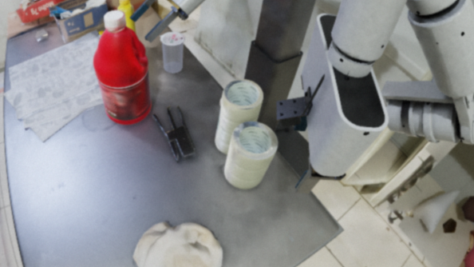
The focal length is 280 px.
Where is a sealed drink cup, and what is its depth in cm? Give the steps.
Position in the image: (170, 62)
Endpoints: (171, 32), (176, 72)
Apparent span = sqrt((176 - 171)**2 + (72 - 32)**2) = 40 px
Physical span ~ 13.0 cm
Depth = focal length * physical span / apparent span = 280 * 13.0 / 40 = 91.0 cm
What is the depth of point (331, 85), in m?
0.232
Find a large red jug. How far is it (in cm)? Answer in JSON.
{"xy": [118, 50], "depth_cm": 58.6}
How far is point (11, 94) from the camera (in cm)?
78.9
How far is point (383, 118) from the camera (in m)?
0.204
